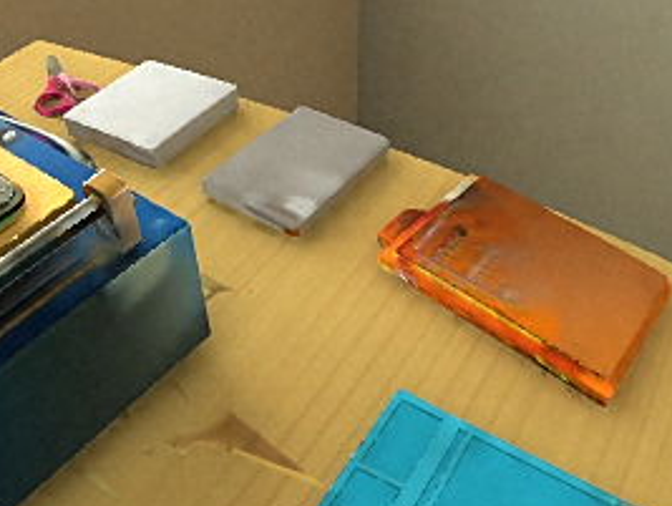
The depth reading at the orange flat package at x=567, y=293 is 354 mm.
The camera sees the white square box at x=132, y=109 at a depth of 468 mm.
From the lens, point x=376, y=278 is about 382 mm away.
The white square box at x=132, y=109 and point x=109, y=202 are 243 mm apart.
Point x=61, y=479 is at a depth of 280 mm.
